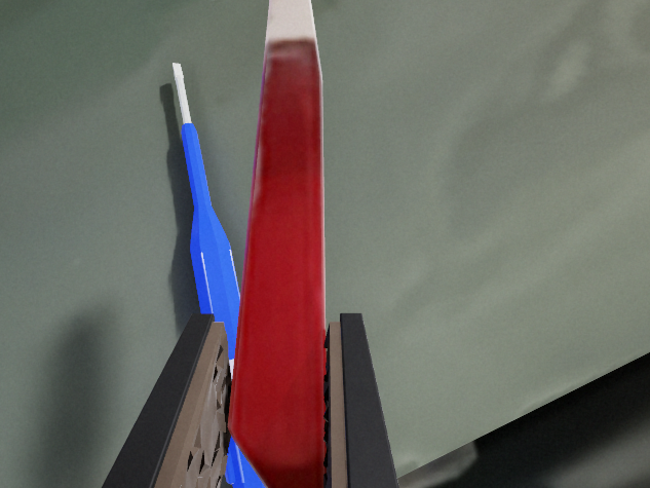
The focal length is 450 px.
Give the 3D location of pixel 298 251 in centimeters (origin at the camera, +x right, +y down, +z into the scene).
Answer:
(-0.5, 0.1, 8.7)

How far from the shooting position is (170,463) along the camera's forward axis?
5.8 centimetres

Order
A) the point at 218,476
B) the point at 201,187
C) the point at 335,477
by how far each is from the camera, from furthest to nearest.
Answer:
the point at 201,187 → the point at 218,476 → the point at 335,477

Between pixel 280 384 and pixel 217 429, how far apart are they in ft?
0.043

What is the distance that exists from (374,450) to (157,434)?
0.029 meters

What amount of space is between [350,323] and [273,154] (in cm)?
3.6

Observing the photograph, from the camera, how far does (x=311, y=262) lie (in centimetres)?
8.7

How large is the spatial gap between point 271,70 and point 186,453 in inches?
2.84

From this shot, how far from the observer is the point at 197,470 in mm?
67

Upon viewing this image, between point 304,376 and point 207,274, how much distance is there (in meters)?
0.080

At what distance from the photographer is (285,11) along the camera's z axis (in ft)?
0.314

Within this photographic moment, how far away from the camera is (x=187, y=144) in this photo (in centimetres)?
16.7

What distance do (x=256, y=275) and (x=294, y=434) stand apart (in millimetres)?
29

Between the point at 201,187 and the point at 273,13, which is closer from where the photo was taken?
the point at 273,13

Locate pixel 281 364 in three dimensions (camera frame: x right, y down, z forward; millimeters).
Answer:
(-8, 22, 83)

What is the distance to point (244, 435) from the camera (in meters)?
0.080

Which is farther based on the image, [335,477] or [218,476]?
[218,476]

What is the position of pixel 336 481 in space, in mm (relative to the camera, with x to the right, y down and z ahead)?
(1, 29, 56)

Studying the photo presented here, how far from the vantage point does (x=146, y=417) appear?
2.50 inches

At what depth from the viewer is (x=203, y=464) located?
0.067 meters

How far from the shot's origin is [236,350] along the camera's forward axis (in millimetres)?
84

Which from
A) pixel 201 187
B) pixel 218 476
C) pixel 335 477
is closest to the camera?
pixel 335 477

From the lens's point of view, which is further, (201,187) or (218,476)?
(201,187)
